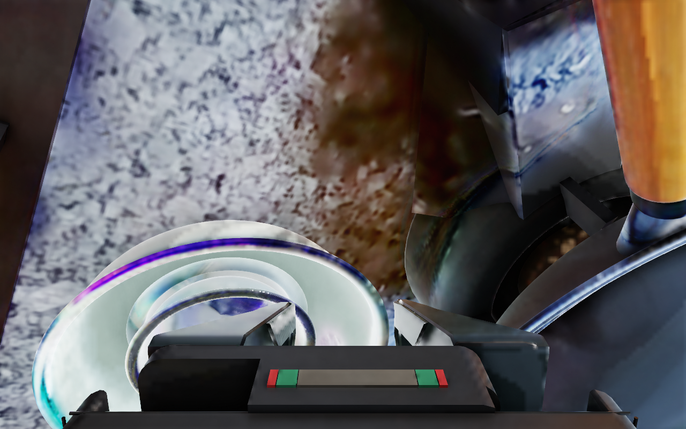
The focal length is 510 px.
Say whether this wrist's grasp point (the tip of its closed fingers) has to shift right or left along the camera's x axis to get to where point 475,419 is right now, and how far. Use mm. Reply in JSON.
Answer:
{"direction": "right", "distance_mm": 21}

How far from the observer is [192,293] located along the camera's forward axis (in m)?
0.375

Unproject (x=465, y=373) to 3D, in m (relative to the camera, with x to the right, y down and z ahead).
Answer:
(0.023, 0.030, 0.097)

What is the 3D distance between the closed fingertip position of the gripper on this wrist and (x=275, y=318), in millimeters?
57

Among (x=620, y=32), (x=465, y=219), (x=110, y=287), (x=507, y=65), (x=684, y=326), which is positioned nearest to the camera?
(x=620, y=32)

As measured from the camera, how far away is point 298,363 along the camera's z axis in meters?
0.101

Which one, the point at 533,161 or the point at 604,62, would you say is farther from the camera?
the point at 533,161

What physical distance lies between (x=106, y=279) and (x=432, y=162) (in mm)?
231

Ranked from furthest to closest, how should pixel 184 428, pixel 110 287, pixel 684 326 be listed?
pixel 110 287 → pixel 684 326 → pixel 184 428

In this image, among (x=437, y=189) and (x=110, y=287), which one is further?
(x=437, y=189)

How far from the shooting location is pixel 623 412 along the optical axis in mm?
89

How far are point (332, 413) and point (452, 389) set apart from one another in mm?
22

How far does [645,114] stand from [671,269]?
115 mm

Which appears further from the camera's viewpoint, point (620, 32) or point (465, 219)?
point (465, 219)

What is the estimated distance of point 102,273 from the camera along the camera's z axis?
1.131 ft

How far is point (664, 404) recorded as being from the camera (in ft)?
0.816

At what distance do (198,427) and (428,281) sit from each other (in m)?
0.346

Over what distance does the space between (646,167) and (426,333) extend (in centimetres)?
10.7

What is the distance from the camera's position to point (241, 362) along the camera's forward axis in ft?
0.337

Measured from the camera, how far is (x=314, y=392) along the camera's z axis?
0.092 m

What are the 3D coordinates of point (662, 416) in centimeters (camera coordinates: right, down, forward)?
(15.8, 10.0, 25.2)

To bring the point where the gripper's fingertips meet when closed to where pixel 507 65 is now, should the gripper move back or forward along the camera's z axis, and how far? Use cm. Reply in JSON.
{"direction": "forward", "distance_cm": 9.3}

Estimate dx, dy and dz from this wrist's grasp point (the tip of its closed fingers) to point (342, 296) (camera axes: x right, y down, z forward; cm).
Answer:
(-0.1, 3.3, 26.5)

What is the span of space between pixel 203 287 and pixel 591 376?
261 mm

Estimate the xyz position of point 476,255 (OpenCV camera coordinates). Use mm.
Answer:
(97, 30, 370)

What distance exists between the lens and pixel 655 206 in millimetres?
199

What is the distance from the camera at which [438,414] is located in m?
0.089
